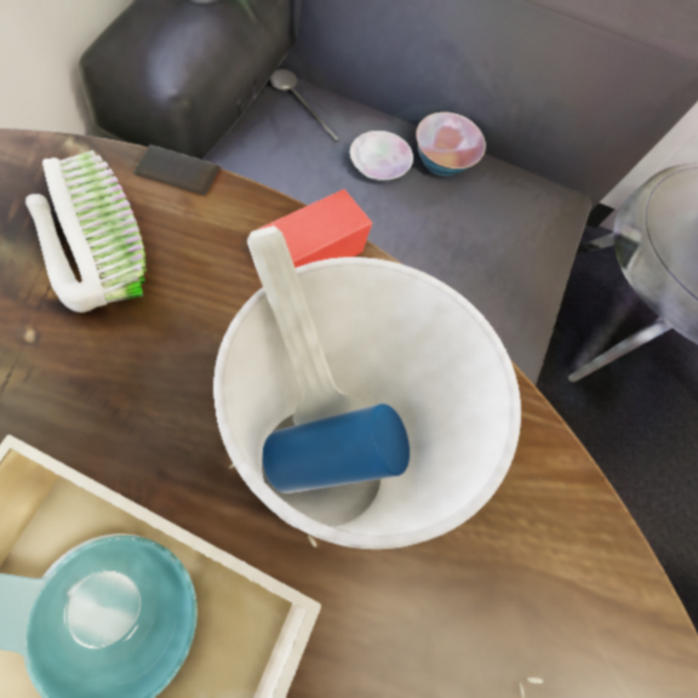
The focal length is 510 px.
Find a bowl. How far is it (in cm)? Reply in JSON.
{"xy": [395, 156], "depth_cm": 129.0}
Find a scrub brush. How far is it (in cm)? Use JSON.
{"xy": [129, 267], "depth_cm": 27.8}
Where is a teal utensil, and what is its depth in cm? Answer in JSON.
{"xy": [80, 631], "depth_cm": 20.4}
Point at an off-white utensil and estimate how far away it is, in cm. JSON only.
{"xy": [281, 289], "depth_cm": 14.7}
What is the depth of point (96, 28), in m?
1.143
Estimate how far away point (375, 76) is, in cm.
129.8
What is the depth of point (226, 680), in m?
0.209
